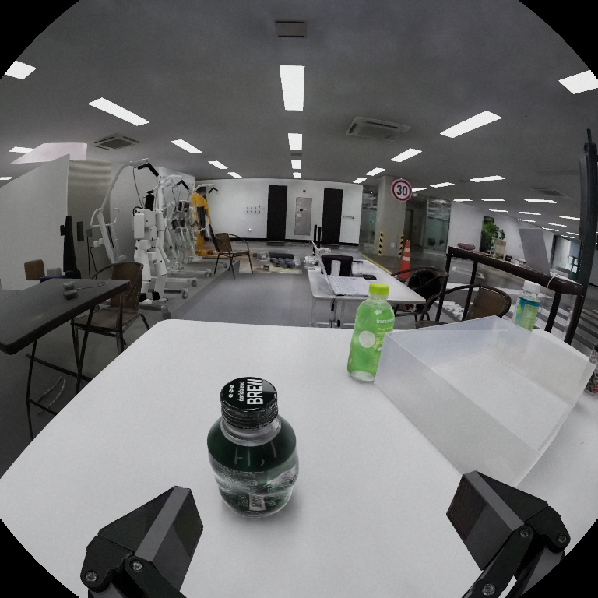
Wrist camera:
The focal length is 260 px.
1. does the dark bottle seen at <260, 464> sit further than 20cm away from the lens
no
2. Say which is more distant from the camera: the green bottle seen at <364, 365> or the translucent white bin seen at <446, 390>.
green bottle
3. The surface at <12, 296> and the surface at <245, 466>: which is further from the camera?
surface at <12, 296>
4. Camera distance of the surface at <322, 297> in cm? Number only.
116.7
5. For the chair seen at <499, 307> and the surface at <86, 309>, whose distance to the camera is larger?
chair seen at <499, 307>
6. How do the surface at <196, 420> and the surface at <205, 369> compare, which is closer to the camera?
surface at <196, 420>
